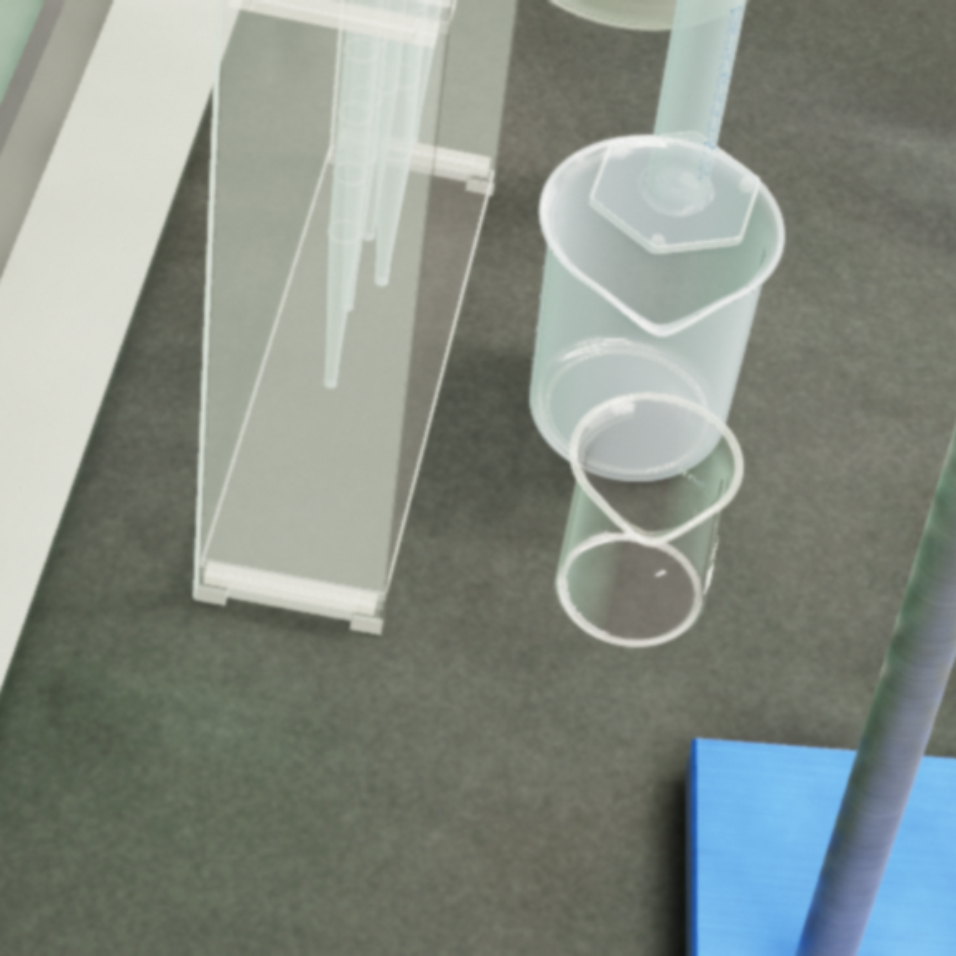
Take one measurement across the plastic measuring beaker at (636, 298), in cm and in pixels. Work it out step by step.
Physical size ~ 5.0 cm
Endpoints: (541, 294), (756, 305)
Size in pixels = sqrt((756 - 541)**2 + (305 - 294)**2) = 215 px
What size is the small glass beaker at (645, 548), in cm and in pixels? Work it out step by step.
Physical size ~ 5.8 cm
Endpoints: (634, 647), (663, 393)
Size in pixels = sqrt((663 - 634)**2 + (647 - 393)**2) = 256 px
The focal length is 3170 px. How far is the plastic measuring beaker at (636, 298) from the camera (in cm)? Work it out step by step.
Distance = focal length * physical size / size in pixels = 3170 * 5.0 / 215 = 73.7 cm
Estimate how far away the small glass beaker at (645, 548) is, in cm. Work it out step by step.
Distance = focal length * physical size / size in pixels = 3170 * 5.8 / 256 = 71.8 cm
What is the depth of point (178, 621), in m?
0.70
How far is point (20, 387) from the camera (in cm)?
172.5
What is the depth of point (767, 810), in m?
0.68
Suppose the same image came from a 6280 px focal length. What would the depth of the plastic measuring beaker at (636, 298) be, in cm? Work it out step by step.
Distance = focal length * physical size / size in pixels = 6280 * 5.0 / 215 = 146.0 cm
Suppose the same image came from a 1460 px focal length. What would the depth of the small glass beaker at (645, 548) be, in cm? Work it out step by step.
Distance = focal length * physical size / size in pixels = 1460 * 5.8 / 256 = 33.1 cm
